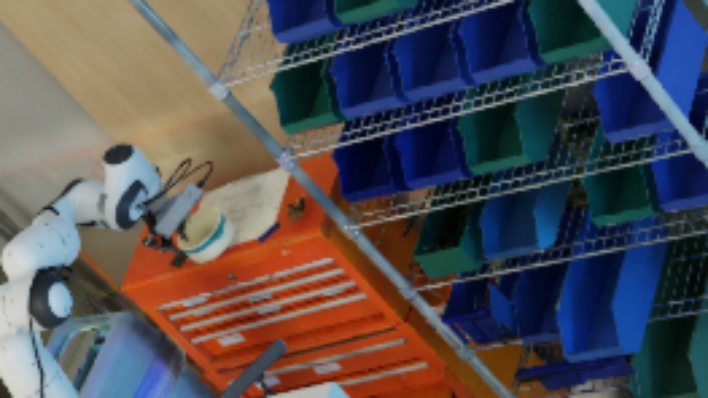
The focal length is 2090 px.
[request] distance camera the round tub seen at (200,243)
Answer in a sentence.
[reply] Measured from the camera, the round tub seen at (200,243) is 4.69 m away.
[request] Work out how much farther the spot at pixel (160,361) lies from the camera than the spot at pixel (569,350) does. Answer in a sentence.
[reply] Depth-wise, the spot at pixel (160,361) exceeds the spot at pixel (569,350) by 0.68 m.
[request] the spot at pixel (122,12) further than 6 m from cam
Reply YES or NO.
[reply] NO
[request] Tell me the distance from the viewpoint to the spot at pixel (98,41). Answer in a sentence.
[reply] The camera is separated from the spot at pixel (98,41) by 4.76 m.
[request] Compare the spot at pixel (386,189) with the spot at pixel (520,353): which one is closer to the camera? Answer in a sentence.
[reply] Between the spot at pixel (386,189) and the spot at pixel (520,353), the one closer to the camera is the spot at pixel (386,189).
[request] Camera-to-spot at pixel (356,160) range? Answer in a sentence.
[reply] From where the picture was taken, the spot at pixel (356,160) is about 4.51 m away.
